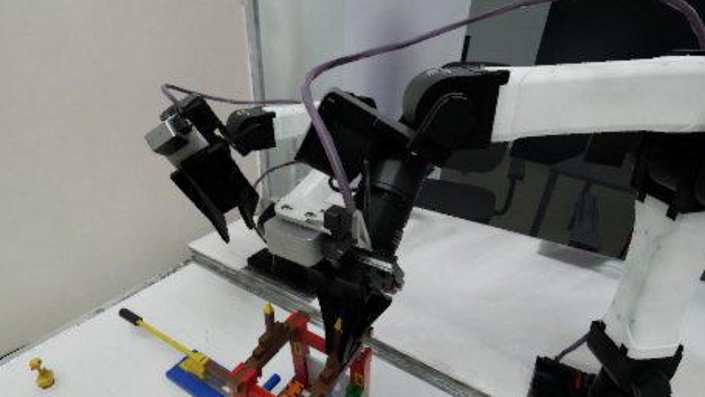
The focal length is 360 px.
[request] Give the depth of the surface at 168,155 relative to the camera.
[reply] 494 millimeters
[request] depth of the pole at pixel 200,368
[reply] 504 millimeters
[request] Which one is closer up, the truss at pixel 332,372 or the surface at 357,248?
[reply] The surface at 357,248
